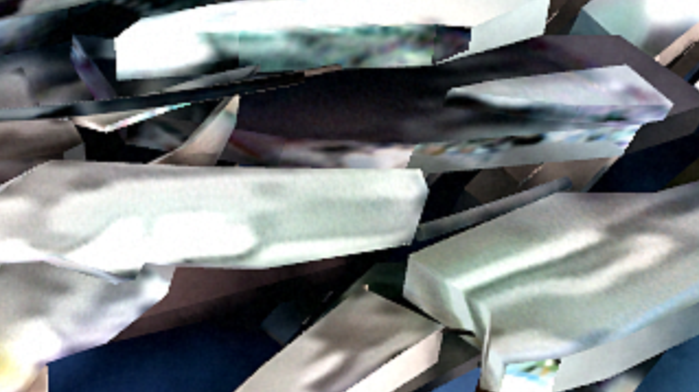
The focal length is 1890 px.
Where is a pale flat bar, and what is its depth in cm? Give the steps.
Position in the image: (224, 206)
Endpoints: (169, 266), (172, 166)
Span in pixels = √((172 − 169)² + (266 − 166)²) = 100 px
Physical span ≈ 1.7 cm
Depth = focal length × physical span ÷ span in pixels = 1890 × 1.7 ÷ 100 = 32.1 cm
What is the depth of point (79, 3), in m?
0.356
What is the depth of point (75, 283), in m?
0.330
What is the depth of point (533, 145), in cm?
35.7
